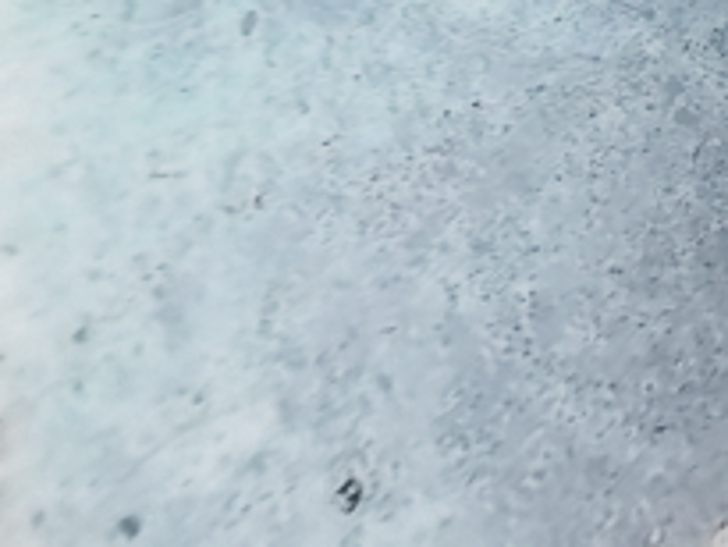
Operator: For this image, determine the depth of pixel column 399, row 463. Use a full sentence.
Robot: Measured from the camera, pixel column 399, row 463 is 5 ft away.
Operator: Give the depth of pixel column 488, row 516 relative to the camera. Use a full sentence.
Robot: From the viewpoint of this photo, pixel column 488, row 516 is 4 ft away.
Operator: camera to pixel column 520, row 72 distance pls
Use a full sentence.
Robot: Looking through the camera, pixel column 520, row 72 is about 5 ft away.
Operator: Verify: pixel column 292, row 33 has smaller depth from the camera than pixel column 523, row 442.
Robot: No
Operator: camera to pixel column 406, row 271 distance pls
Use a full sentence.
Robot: From where the picture was taken, pixel column 406, row 271 is about 5 ft away.
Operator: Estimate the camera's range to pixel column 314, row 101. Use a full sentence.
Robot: Pixel column 314, row 101 is at a depth of 6 ft.
